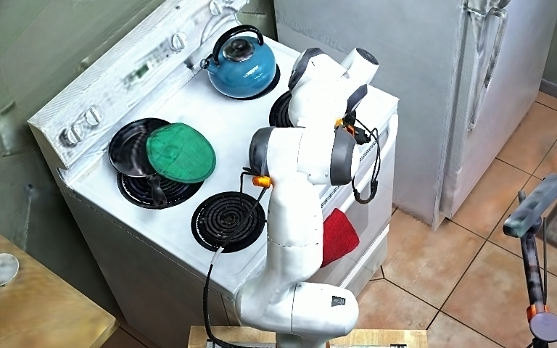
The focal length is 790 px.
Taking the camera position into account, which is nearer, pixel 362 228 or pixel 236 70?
pixel 236 70

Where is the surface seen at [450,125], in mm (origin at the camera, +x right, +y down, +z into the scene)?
(550, -155, 2546)

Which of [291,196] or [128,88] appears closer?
[291,196]

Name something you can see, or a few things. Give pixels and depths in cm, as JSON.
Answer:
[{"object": "blue kettle", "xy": [243, 73], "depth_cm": 223.3}, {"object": "green cloth", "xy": [191, 154], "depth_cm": 215.7}, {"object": "fridge door", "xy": [502, 98], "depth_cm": 273.8}]

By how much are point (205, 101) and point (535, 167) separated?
1.529 metres

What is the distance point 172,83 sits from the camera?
235.6 centimetres

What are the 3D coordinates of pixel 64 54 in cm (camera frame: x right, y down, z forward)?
(-57.3, -31.9, 212.4)

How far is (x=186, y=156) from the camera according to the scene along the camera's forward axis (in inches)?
84.48

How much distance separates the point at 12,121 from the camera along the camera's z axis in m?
2.081

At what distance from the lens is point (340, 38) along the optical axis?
8.499 ft

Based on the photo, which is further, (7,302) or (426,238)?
(426,238)

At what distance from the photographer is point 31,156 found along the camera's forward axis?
7.220 feet

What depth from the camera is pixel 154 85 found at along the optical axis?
219.8 centimetres

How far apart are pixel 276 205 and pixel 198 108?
0.882m

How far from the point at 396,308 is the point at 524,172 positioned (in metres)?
0.805

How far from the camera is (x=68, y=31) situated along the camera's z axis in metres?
2.099

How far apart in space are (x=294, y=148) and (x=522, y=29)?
1.335 m

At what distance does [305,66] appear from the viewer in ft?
5.728
